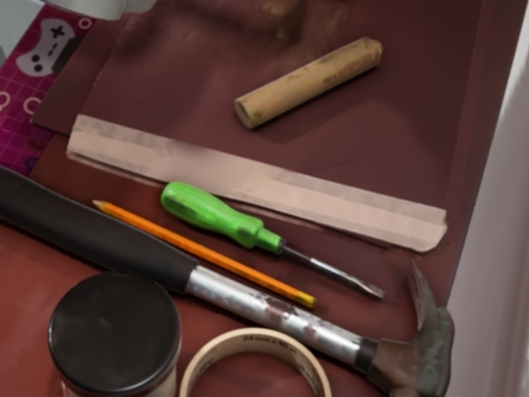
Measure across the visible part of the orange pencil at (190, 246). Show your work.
Physical size ≈ 16.5 cm
Opposite edges: (91, 200), (315, 304)
Apparent size = √((315 − 91)² + (304 − 200)²) = 247 px
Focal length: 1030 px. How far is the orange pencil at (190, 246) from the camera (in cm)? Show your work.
Distance from the camera = focal length × physical size ÷ apparent size = 1030 × 16.5 ÷ 247 = 68.8 cm
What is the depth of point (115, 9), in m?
0.514
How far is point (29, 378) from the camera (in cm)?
62.5
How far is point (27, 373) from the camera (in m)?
0.627
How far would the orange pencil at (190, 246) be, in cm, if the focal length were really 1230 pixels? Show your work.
Distance from the camera = focal length × physical size ÷ apparent size = 1230 × 16.5 ÷ 247 = 82.2 cm
